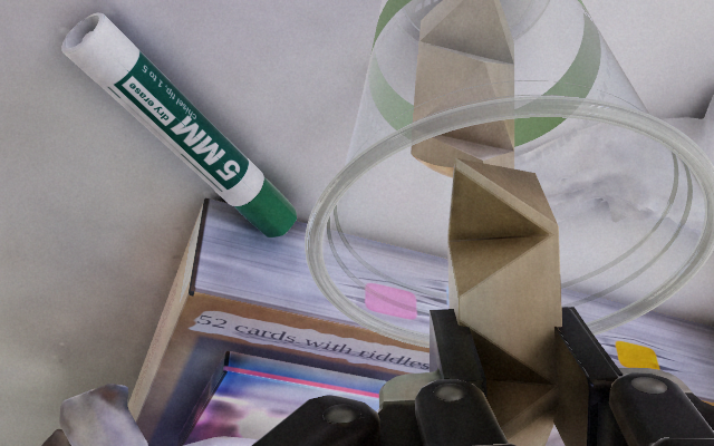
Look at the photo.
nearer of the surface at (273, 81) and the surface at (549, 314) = The surface at (549, 314).
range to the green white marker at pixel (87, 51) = 9.5 inches.
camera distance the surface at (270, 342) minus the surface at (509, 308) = 6.8 inches.
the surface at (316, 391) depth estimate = 13.4 inches.
